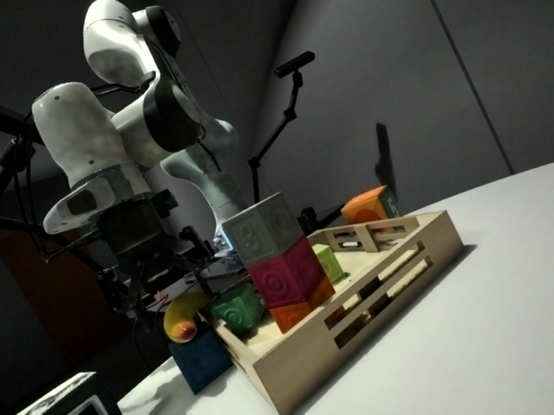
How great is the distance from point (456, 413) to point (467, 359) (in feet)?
0.147

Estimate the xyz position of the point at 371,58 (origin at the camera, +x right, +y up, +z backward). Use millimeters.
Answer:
(399, 631, -1294)

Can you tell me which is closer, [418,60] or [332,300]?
[332,300]

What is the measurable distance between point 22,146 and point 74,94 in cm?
24.1

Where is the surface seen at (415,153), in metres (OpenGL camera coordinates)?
(0.602, 0.236, -1.323)

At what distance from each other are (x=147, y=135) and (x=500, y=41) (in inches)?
43.23

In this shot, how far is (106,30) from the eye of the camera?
54.9cm

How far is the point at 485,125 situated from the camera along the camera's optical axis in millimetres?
1078

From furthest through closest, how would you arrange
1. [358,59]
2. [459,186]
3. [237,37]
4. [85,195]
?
1. [237,37]
2. [358,59]
3. [459,186]
4. [85,195]

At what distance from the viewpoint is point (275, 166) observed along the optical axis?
2.180 m

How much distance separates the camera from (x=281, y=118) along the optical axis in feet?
6.248

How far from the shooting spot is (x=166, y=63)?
54.6 centimetres

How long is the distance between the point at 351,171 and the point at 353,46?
1.989ft

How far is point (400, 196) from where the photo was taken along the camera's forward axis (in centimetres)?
147.8

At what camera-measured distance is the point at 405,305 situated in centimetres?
31.5

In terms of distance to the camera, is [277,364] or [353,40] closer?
[277,364]

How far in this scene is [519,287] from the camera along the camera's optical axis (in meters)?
0.257

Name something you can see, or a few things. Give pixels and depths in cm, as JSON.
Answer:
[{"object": "blue block", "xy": [208, 357], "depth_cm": 36.7}, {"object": "green block", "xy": [242, 313], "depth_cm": 44.3}, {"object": "pink block", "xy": [280, 277], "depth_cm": 30.6}, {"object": "gray block", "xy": [271, 225], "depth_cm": 30.2}, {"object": "yellow banana", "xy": [175, 323], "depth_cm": 35.5}]
